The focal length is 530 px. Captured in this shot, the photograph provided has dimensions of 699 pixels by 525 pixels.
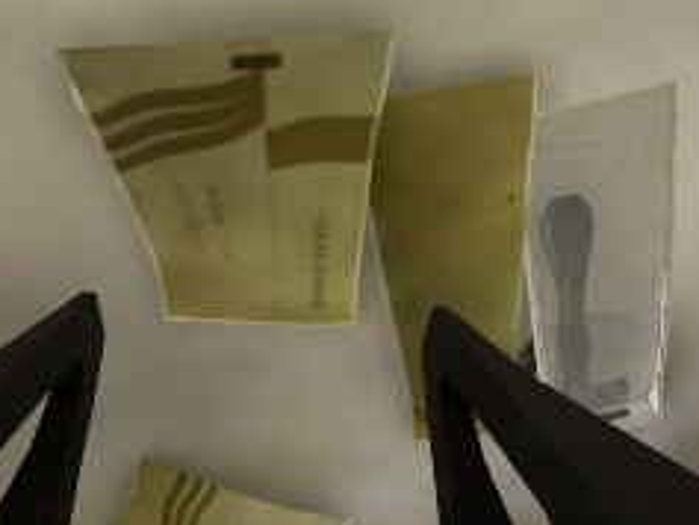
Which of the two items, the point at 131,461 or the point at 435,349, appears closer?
the point at 435,349

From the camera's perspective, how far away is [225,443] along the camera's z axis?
0.216m

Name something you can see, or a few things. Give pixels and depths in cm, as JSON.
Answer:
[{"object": "striped sachet", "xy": [284, 119], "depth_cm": 10.6}, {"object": "packaged razor", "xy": [611, 225], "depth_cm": 13.5}]

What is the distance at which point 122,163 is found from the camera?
108mm

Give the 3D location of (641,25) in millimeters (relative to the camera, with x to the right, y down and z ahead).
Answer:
(71, -52, 103)

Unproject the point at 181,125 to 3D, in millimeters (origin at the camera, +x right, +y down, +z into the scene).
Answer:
(-34, -28, 101)

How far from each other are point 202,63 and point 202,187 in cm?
3.1

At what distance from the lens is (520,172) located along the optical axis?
0.414 feet

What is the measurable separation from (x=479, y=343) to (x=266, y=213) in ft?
0.195

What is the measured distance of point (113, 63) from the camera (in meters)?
0.088

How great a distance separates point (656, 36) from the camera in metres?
0.105

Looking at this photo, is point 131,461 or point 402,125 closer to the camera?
point 402,125

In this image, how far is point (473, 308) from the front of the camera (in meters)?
0.154

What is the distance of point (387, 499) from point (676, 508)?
212mm

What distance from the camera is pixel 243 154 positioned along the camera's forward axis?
10.9cm

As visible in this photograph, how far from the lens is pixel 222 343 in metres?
0.182

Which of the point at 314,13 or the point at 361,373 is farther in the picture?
the point at 361,373

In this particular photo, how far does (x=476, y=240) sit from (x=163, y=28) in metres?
0.093
